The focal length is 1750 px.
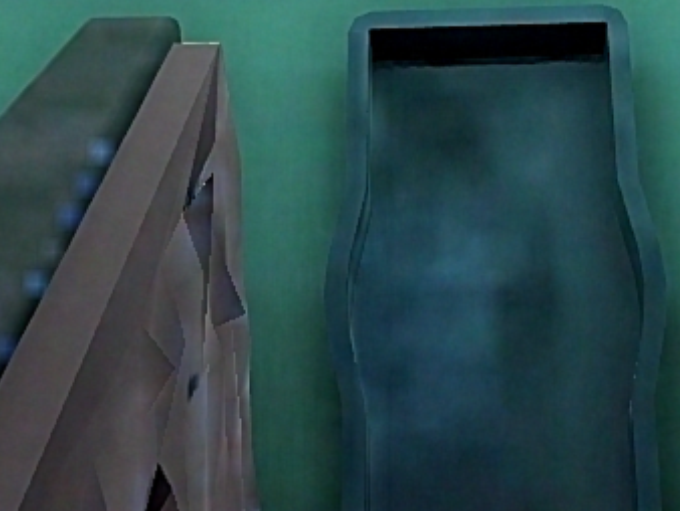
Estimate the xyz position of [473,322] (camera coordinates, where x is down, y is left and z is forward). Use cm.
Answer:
(0.3, -0.7, 9.0)

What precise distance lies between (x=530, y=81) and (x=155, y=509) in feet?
0.154

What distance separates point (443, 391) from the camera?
0.089 metres

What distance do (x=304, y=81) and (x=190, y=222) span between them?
36 millimetres

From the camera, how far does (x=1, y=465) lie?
0.139ft

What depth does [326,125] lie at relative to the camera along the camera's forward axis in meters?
0.098

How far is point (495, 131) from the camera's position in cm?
9.5

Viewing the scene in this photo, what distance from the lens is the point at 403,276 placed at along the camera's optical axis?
92mm

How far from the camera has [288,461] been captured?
0.090 m

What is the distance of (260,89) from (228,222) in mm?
28

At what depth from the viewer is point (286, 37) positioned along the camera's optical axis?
0.101 meters

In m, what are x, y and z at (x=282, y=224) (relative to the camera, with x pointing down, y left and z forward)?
(-0.002, 0.003, 0.096)

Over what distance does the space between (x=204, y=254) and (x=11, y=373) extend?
0.020 meters

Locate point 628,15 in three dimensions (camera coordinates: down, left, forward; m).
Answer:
(-0.014, -0.017, 0.100)

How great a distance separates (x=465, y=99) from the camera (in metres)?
0.096

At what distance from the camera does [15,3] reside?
0.103m
